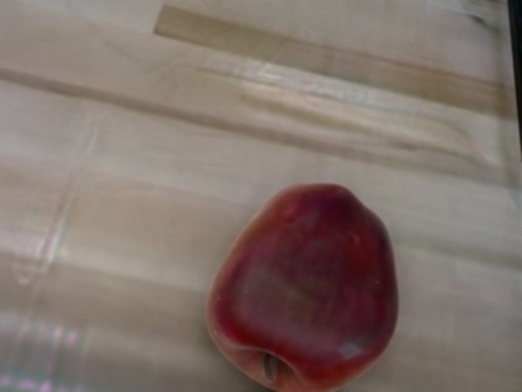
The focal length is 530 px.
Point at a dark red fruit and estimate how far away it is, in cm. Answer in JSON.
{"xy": [285, 300], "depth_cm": 16.2}
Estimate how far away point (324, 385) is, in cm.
16.8
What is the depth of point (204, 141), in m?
0.254
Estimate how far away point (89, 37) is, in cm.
27.3
